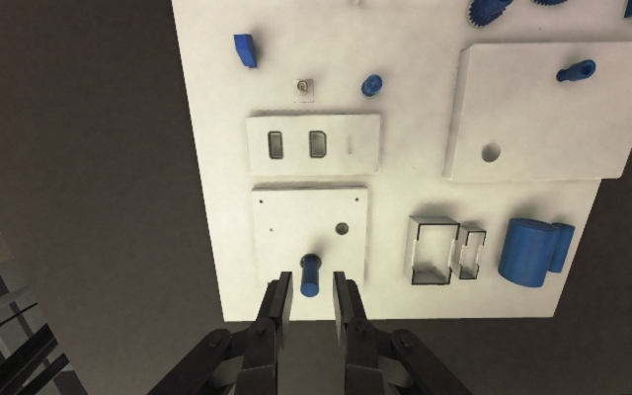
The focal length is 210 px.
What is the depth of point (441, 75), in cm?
17.6
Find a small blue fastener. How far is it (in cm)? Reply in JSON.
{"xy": [574, 70], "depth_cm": 15.2}
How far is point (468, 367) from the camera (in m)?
0.272
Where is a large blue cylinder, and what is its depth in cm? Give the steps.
Location: (529, 264)
Edges: (519, 285), (535, 220)
Size in pixels = √((535 - 519)² + (285 - 220)²) = 67 px
Physical size ≈ 6.4 cm
Depth = focal length × physical size / size in pixels = 210 × 6.4 / 67 = 20.1 cm
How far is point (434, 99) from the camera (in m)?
0.180
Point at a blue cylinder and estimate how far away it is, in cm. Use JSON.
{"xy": [309, 282], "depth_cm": 17.2}
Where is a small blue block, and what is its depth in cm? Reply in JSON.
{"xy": [247, 46], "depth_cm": 14.8}
